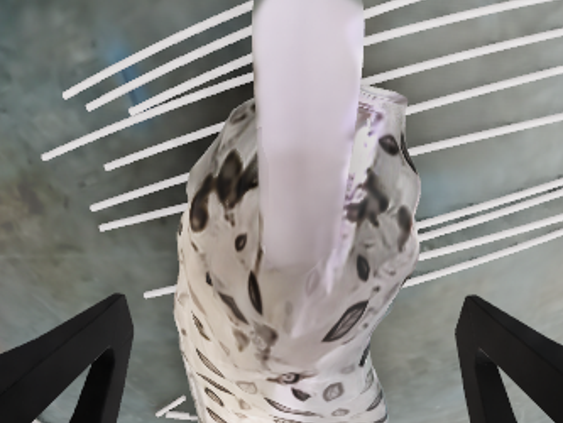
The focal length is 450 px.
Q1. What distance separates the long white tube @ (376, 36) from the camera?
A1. 4.7 in.

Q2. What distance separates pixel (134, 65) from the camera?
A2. 4.9 in.

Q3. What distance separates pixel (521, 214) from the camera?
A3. 6.2 in.

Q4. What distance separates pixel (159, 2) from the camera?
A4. 4.5 in.

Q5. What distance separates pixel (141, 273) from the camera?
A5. 6.8 in.

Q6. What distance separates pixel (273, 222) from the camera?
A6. 4.2 in.

